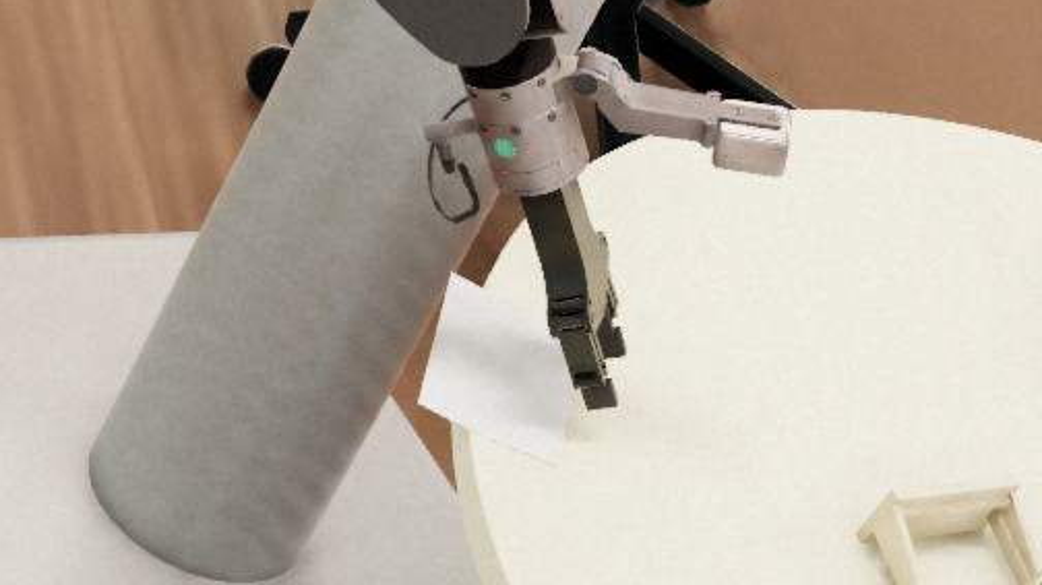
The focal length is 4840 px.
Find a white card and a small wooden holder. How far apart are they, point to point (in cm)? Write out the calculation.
White card: pixel (478, 389), depth ≈ 283.5 cm
Small wooden holder: pixel (989, 503), depth ≈ 289.0 cm
Gap across the image ≈ 31.6 cm
Depth gap = 289.0 − 283.5 = 5.5 cm
Total distance = √(gap across the image² + depth gap²) = √(31.6² + 5.5²) = 32.1 cm
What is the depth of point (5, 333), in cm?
353.1
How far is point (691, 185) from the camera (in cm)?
310.6
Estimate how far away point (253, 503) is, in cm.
336.1
